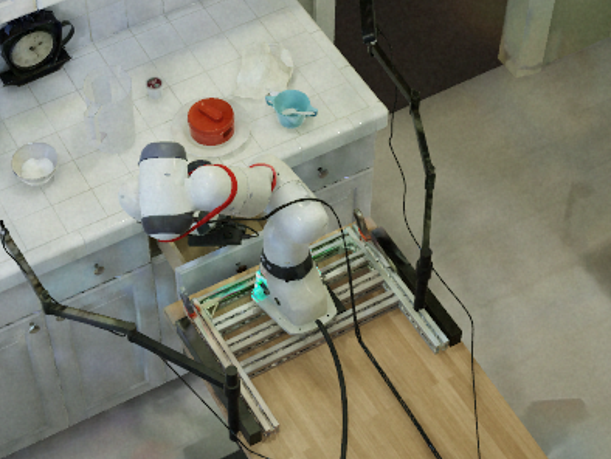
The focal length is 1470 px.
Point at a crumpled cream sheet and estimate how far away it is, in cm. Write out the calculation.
Pixel: (275, 69)
Opposite edges: (240, 65), (289, 77)
Span in the image = √((289 − 240)² + (77 − 65)²) = 50 px
True span ≈ 14.3 cm
Distance from the camera = focal length × true span / span in the image = 1470 × 14.3 / 50 = 420.4 cm
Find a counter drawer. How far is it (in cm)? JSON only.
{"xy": [326, 172], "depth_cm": 394.9}
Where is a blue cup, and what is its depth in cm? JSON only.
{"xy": [279, 101], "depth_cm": 389.1}
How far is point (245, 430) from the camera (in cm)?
341.7
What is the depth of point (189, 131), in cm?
386.4
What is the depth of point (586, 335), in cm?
453.2
